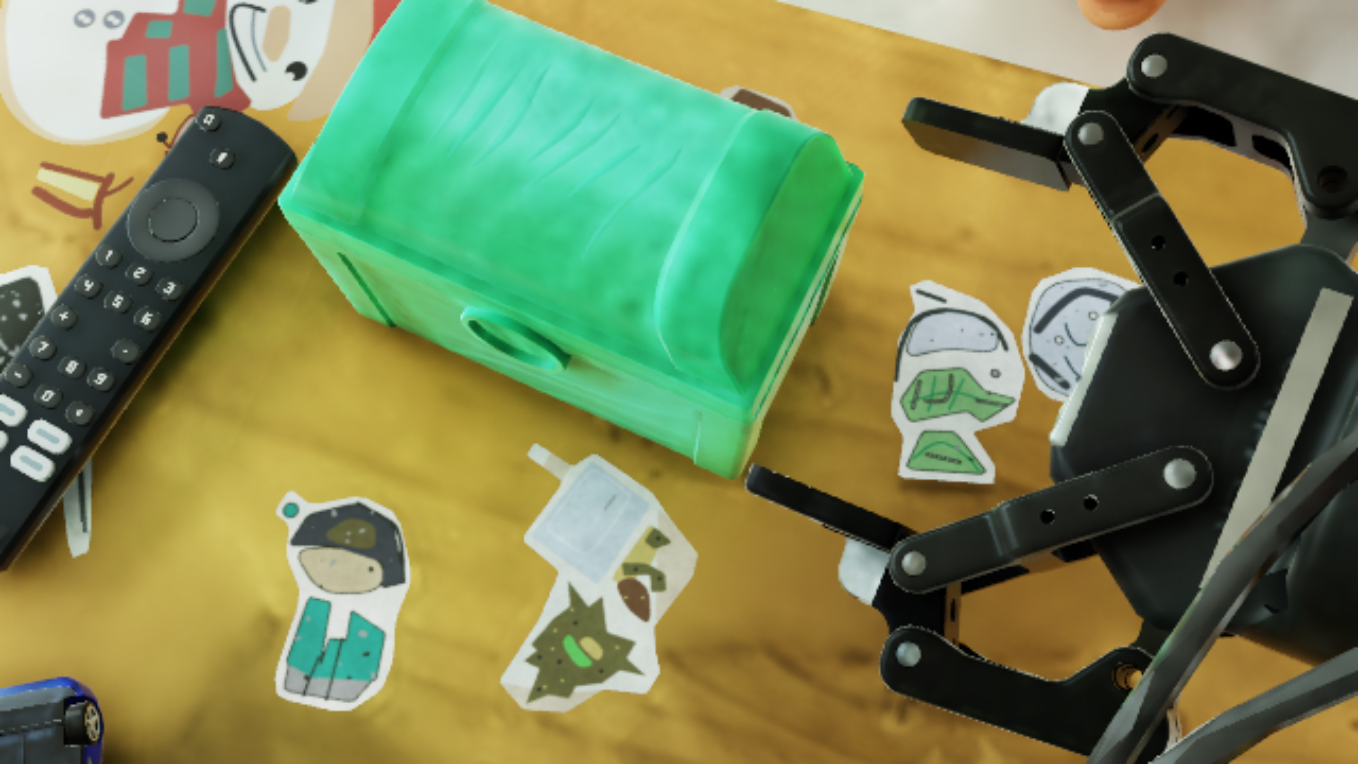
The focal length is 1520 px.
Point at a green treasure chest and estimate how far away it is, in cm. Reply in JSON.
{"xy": [643, 236], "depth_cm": 36.6}
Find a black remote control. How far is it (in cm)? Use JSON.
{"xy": [185, 228], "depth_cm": 45.9}
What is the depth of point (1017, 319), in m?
0.463
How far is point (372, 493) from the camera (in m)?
0.446
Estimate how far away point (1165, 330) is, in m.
0.311
